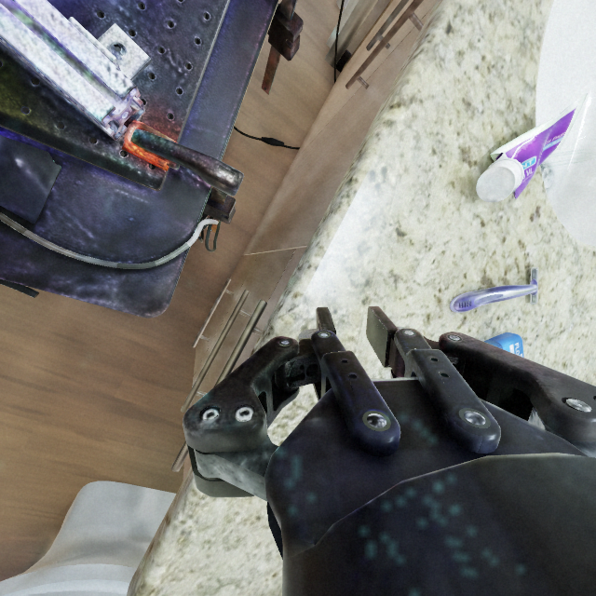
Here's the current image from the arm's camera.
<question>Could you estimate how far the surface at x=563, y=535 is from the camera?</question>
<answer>3 cm</answer>
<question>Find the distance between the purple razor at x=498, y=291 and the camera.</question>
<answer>27 cm</answer>
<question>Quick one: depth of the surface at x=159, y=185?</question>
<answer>27 cm</answer>
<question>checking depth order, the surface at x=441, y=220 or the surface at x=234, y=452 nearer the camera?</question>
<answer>The surface at x=234, y=452</answer>
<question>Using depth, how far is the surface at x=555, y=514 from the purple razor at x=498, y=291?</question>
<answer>30 cm</answer>
